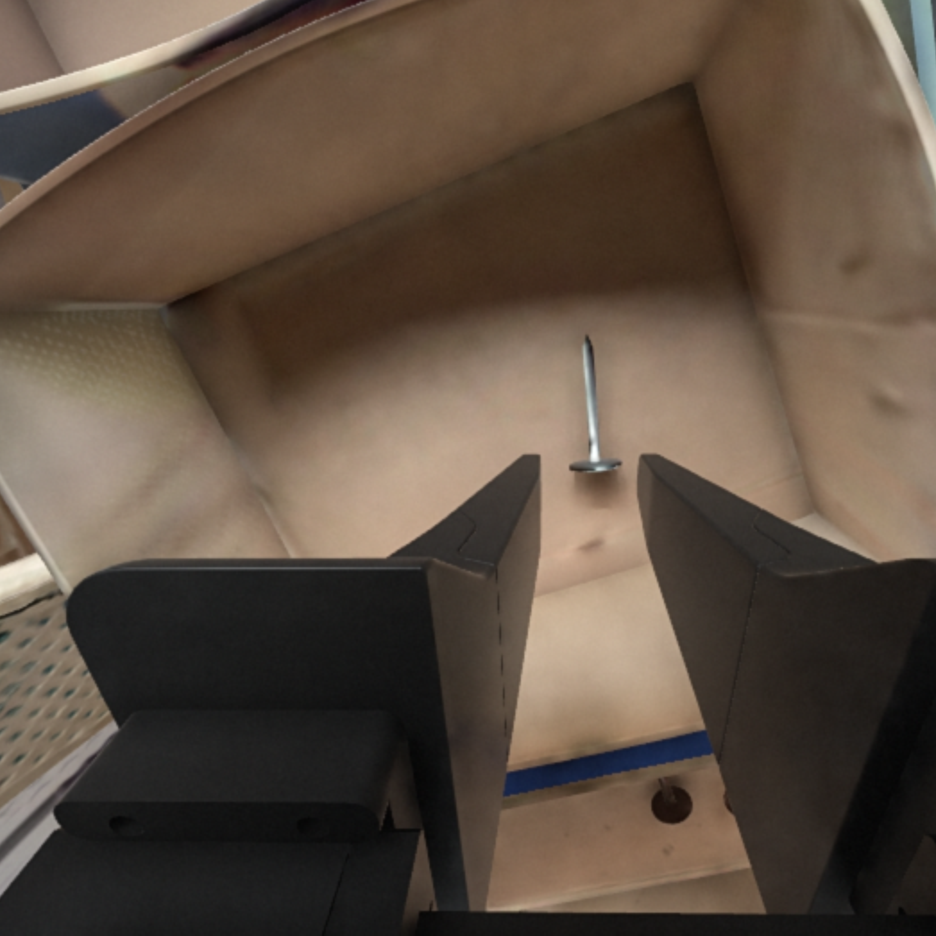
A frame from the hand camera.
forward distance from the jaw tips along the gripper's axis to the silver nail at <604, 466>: 1.0 in
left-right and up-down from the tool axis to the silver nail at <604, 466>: 0.3 in right and 0.4 in down
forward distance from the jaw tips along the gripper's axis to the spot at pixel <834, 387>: 0.6 in
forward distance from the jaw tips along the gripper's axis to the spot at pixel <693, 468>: 1.5 in
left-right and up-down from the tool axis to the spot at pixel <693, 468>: 1.4 in right and 0.7 in down
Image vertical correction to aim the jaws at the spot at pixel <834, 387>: Up
